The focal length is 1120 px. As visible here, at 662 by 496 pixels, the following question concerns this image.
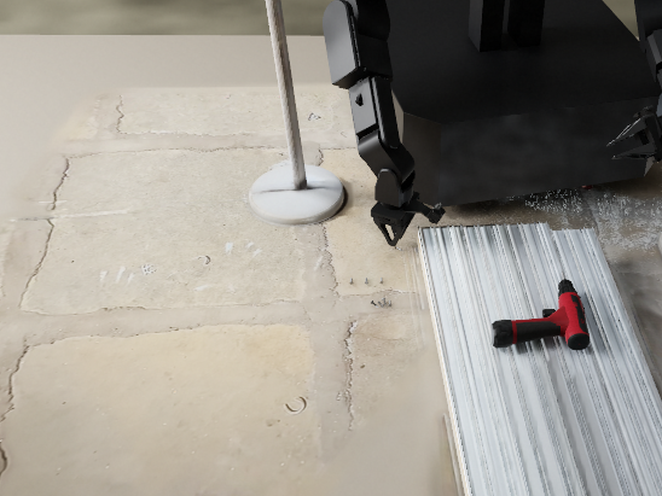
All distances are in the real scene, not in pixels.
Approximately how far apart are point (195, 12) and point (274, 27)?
102.1 cm

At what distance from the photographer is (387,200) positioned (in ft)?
7.24

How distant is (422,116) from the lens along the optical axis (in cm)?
226.2

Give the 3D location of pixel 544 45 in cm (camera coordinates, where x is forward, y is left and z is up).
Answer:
(249.1, -47.8, 45.6)

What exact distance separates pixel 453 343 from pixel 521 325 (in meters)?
0.13

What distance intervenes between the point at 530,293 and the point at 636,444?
414 millimetres

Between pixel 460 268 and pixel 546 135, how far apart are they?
354 mm

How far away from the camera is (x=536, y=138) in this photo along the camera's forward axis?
2314 millimetres

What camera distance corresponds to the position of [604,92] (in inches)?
91.69

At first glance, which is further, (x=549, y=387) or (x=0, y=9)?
(x=0, y=9)

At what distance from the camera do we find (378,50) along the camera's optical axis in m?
2.21

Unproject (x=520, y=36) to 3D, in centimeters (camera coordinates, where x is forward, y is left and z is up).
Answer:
(246.7, -41.9, 46.9)

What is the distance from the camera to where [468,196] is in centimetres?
236.8

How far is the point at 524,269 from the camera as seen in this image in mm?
2196

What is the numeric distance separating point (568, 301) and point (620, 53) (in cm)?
70.2

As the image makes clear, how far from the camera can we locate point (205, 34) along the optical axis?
306.7 centimetres

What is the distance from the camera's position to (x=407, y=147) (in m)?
2.32

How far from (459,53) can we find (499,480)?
1058 mm

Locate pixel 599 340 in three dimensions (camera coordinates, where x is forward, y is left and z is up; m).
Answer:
(2.027, -0.495, -0.171)
